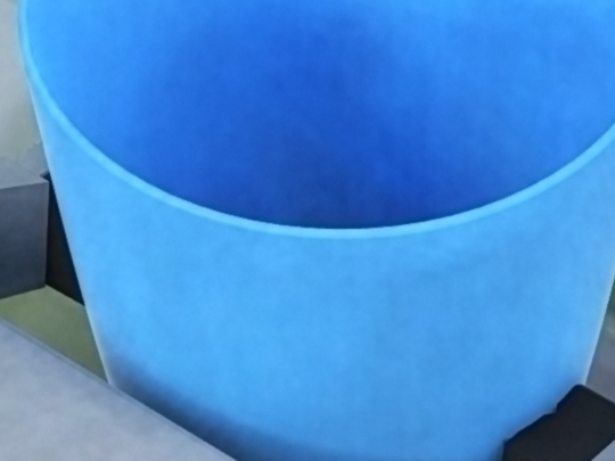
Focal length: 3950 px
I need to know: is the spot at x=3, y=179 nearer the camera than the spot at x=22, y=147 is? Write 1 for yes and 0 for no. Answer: 1
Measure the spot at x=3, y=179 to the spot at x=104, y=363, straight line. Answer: 3.1 cm.
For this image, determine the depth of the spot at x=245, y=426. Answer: 46.3 cm.
